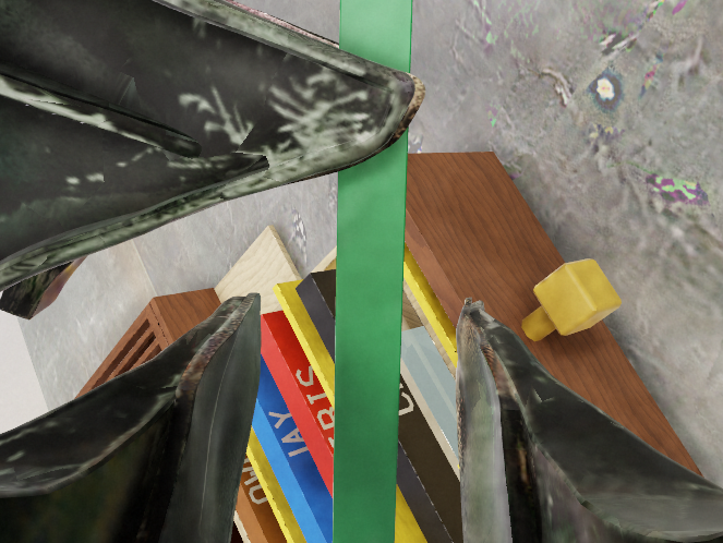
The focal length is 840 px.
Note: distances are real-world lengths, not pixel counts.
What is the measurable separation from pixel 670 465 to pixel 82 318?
0.619m

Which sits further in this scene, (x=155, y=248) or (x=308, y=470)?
(x=155, y=248)

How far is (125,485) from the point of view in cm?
8.6

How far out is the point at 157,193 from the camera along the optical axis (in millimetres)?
141

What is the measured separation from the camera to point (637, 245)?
0.331m

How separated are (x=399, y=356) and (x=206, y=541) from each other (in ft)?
0.168

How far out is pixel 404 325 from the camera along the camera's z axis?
0.363m

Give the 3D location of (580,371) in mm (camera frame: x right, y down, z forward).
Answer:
(80, 36, 306)

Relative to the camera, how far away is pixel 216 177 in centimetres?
14.0

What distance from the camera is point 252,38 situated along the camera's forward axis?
13.1cm

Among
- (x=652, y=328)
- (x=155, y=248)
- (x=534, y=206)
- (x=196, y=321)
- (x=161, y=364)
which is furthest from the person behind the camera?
(x=155, y=248)

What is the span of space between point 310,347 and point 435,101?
13.0 centimetres

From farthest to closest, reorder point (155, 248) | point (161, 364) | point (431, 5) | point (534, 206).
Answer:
point (155, 248), point (431, 5), point (534, 206), point (161, 364)

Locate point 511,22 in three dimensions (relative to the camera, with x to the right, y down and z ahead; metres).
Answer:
(0.064, -0.106, 0.358)

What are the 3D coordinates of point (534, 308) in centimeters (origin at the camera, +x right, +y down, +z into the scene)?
(6.4, 1.4, 31.2)

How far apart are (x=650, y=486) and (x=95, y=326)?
1.986 feet

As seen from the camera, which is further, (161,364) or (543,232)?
(543,232)

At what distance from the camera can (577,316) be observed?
0.911 ft

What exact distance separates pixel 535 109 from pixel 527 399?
272 millimetres

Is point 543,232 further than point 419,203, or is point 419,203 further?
point 543,232

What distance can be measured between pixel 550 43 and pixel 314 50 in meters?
0.239

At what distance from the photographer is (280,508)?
0.378 m

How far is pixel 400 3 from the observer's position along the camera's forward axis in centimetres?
13.8
